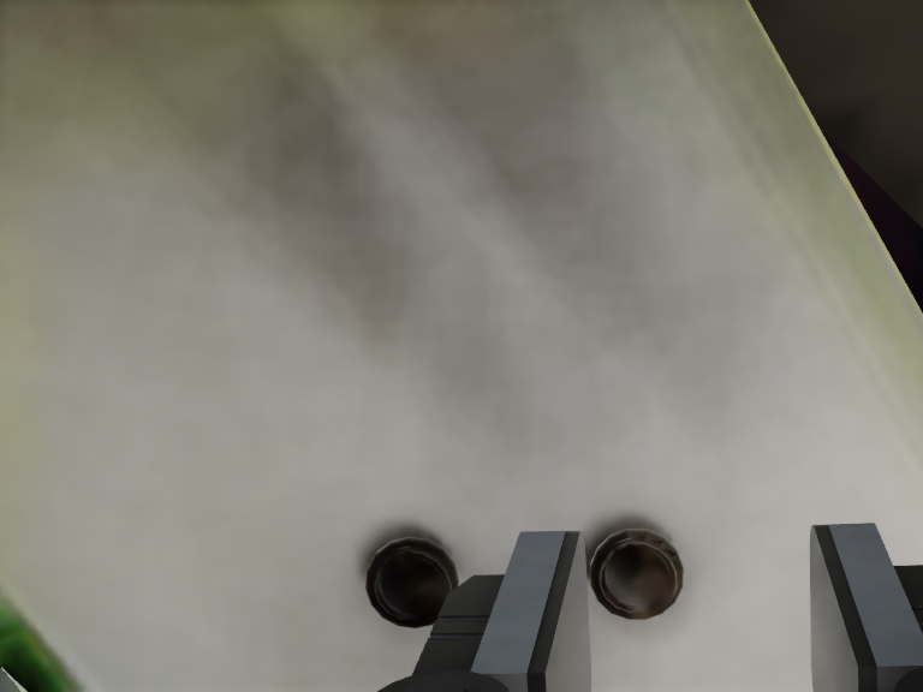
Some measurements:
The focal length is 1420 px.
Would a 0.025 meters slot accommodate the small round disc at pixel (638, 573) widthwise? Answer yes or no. yes
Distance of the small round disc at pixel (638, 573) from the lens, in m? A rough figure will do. Roughly 0.21 meters.
